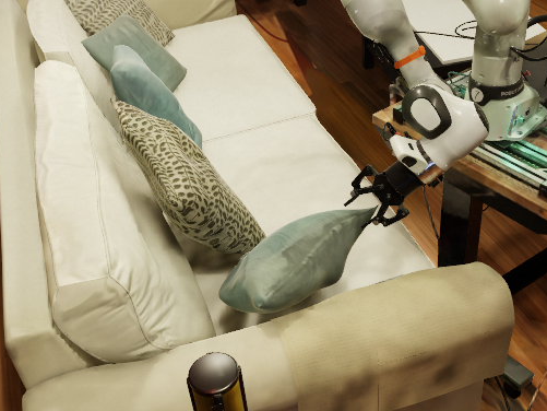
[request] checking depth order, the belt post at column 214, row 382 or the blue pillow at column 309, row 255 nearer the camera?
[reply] The belt post is closer to the camera.
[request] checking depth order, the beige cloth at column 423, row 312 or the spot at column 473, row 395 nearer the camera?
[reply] The beige cloth at column 423, row 312 is closer to the camera.
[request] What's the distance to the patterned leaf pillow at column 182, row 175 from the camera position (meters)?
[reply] I'd estimate 1.63 m.
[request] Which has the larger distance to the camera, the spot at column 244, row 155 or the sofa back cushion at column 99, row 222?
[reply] The spot at column 244, row 155 is the farther one.
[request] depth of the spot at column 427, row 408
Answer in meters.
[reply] Its depth is about 1.78 m.
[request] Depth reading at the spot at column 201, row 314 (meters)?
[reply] Looks like 1.60 m.
